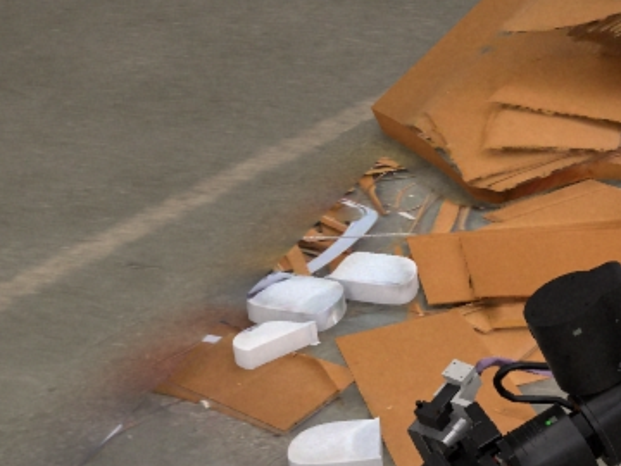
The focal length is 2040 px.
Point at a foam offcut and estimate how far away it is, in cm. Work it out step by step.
Location: (340, 439)
Endpoints: (288, 456), (382, 449)
Size in pixels = sqrt((382 - 288)^2 + (456 - 449)^2) = 94 px
Physical size ≈ 7.5 cm
Depth = focal length * physical size / size in pixels = 2040 * 7.5 / 94 = 162.8 cm
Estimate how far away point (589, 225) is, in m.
1.95
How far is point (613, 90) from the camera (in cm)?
211.0
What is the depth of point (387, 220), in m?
2.02
